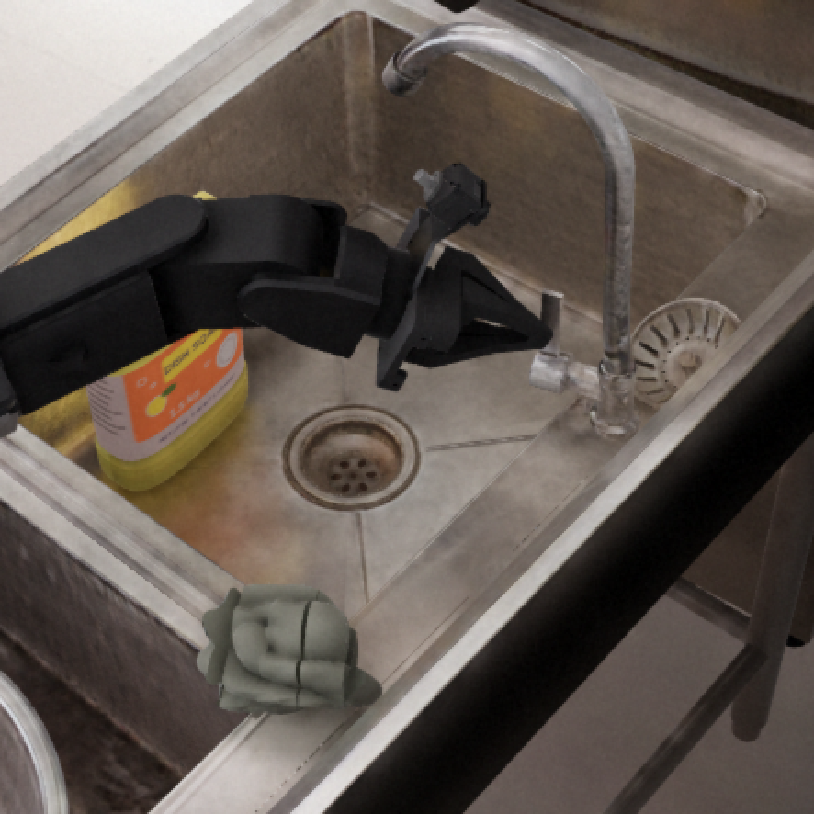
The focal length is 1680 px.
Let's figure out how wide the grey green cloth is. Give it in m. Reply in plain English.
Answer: Approximately 0.092 metres.
